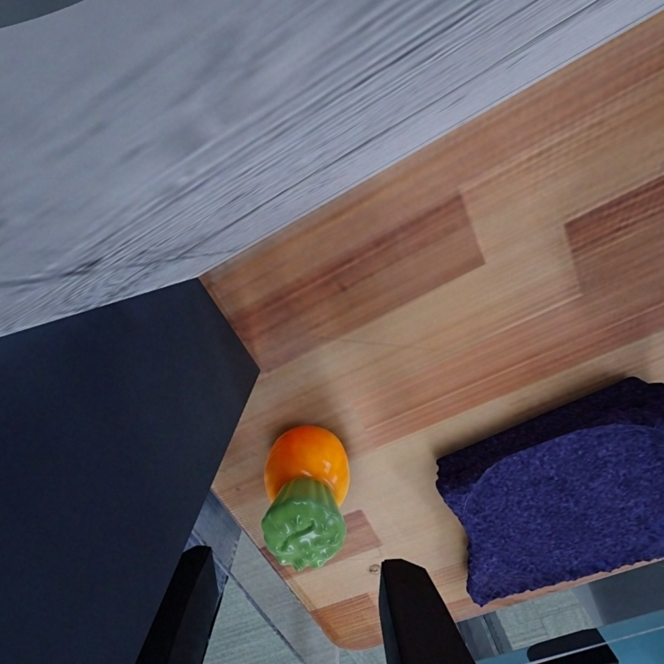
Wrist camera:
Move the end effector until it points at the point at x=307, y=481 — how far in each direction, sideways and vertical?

That's 2 millimetres to the right and 8 millimetres up.

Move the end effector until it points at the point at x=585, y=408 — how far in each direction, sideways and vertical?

That's 121 millimetres to the right and 28 millimetres up.

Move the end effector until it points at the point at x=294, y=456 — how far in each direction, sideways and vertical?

That's 4 millimetres to the left and 11 millimetres up.

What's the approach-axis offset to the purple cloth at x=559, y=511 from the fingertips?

40 millimetres ahead.

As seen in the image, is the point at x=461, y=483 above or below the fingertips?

In the image, the point at x=461, y=483 is above the fingertips.

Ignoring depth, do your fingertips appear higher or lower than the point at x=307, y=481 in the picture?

The fingertips are lower in the picture.

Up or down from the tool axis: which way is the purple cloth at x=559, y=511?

For pointing at the purple cloth at x=559, y=511, the required vertical shift in the end effector's frame is down.

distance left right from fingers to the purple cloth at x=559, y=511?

117 millimetres to the right, roughly.

